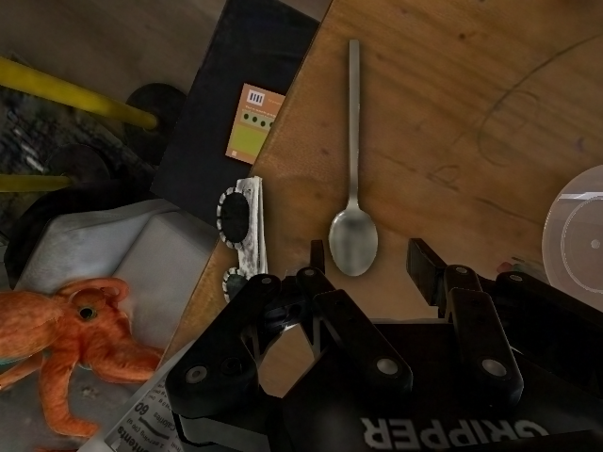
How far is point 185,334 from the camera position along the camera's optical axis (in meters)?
0.24

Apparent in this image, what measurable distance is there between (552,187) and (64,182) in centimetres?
155.1

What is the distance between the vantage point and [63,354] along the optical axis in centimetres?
65.4

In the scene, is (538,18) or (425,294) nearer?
(425,294)

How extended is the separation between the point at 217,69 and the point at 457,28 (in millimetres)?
699

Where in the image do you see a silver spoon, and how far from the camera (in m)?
(352,222), 0.206 m

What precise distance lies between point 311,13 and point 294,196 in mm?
1150

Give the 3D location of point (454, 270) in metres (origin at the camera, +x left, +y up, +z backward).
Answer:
(-0.065, -0.019, -0.115)

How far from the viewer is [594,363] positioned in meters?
0.09

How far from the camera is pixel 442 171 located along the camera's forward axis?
0.635 feet

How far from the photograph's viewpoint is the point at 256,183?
0.19 metres

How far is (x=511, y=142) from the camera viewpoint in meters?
0.18

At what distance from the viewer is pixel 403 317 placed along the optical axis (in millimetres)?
213

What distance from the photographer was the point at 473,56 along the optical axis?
0.18 meters

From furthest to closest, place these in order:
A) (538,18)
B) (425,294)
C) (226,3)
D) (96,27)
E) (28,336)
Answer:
(96,27)
(226,3)
(28,336)
(538,18)
(425,294)

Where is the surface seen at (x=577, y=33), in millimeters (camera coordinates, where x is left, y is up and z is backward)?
(-174, 121, -171)

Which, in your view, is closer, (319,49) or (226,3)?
(319,49)

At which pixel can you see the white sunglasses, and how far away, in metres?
(244, 227), 0.198 metres

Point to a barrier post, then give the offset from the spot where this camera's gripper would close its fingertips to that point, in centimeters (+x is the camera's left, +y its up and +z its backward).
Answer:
(148,113), offset (64.6, 46.2, -91.3)

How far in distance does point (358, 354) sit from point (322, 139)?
0.16 metres
